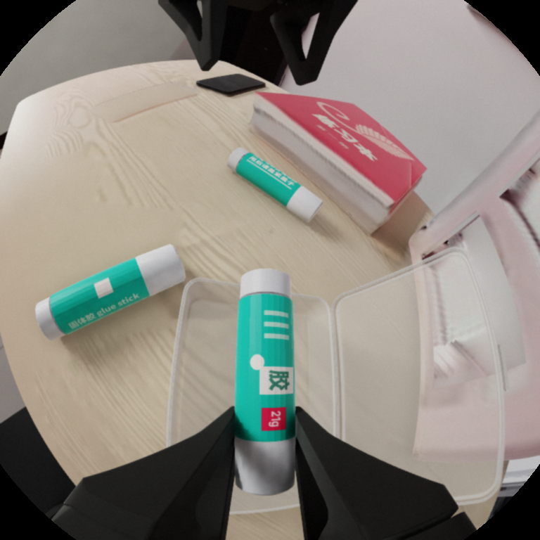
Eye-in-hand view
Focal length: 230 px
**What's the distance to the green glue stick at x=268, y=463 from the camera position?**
Close to 6.2 centimetres.

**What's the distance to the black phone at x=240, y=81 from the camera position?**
Close to 36.2 centimetres.

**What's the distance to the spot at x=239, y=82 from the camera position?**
Close to 35.4 centimetres.

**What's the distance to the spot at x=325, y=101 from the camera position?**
Close to 29.4 centimetres.

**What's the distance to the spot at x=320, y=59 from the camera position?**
Close to 8.3 centimetres.

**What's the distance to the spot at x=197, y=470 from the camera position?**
Close to 3.5 centimetres.

